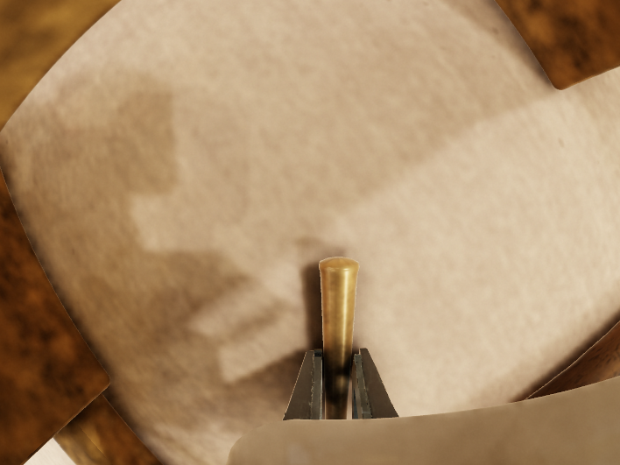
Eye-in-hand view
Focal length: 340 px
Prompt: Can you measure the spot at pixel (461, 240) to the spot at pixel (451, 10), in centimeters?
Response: roughly 8.9 centimeters

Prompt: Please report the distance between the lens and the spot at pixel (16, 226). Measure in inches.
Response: roughly 4.7 inches

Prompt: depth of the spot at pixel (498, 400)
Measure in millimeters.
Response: roughly 121 millimeters

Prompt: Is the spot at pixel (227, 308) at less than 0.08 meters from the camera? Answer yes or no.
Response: no

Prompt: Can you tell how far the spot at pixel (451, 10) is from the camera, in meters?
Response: roughly 0.106 meters

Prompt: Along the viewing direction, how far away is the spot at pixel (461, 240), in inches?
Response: roughly 4.5 inches

